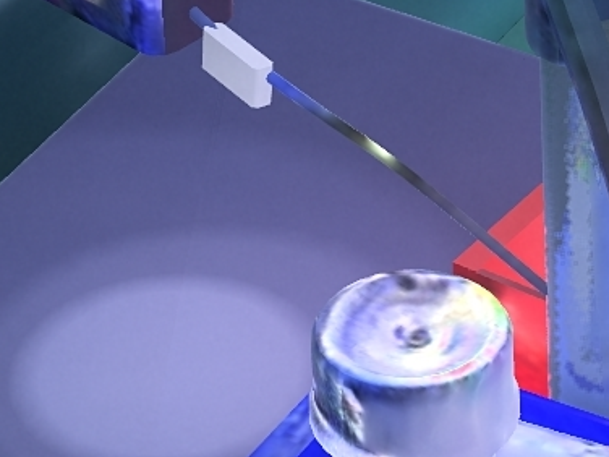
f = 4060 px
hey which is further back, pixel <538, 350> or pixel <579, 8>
Pixel <538, 350>
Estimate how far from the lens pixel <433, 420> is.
856 millimetres
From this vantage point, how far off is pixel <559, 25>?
767 millimetres
